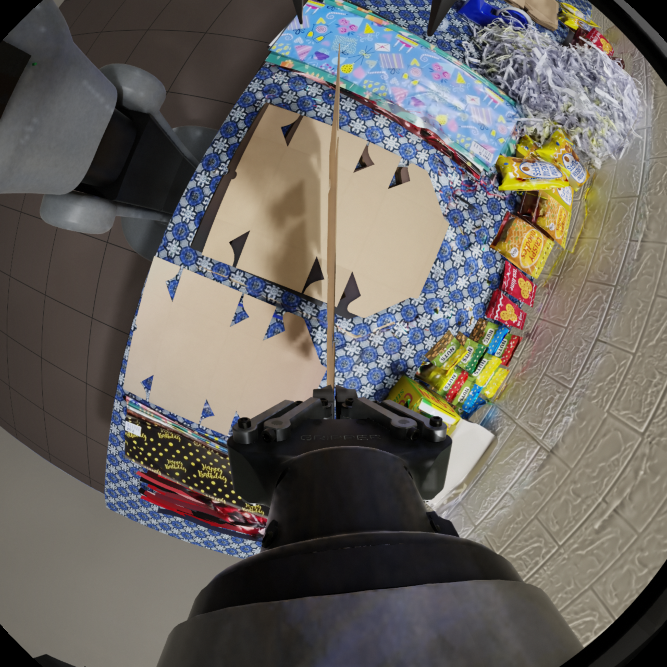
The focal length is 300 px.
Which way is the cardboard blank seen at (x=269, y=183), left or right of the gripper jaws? For the cardboard blank seen at (x=269, y=183), it's left.
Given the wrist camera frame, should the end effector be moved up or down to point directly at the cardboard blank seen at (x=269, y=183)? Up, in the camera frame.
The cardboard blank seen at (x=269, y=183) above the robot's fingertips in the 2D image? Yes.
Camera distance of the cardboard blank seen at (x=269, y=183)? Approximately 50.0 centimeters.
